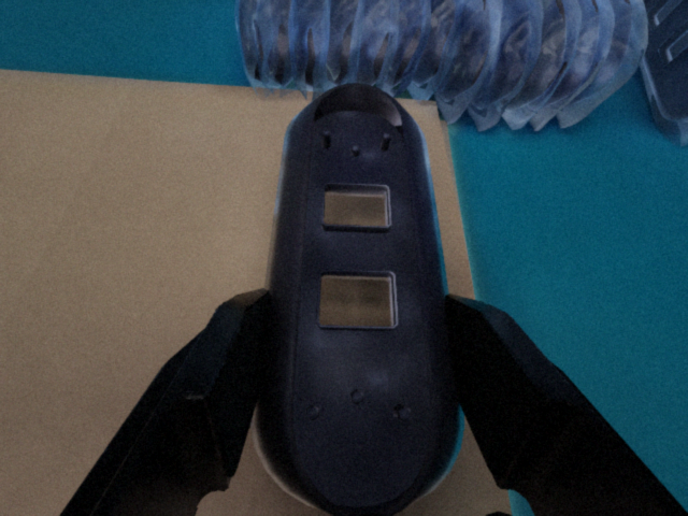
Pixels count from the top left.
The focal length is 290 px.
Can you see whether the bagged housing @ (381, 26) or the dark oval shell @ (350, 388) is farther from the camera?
the bagged housing
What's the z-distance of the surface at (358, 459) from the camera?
about 3.2 inches
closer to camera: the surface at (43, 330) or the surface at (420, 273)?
the surface at (420, 273)
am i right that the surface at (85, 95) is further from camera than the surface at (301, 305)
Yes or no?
yes
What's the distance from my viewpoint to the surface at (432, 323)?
about 3.3 inches
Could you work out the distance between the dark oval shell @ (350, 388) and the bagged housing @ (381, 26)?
about 7.2 inches
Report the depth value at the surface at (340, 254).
about 4.2 inches
